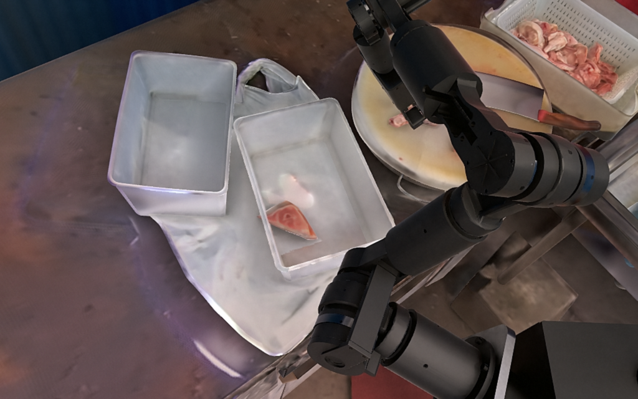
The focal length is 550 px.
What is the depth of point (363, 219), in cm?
111.0
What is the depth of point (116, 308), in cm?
97.8
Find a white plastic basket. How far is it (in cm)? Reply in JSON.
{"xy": [577, 4], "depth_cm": 138.2}
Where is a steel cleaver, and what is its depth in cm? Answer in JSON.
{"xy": [523, 99], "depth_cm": 116.8}
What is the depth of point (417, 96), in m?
0.62
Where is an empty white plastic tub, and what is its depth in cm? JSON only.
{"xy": [189, 127], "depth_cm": 116.7}
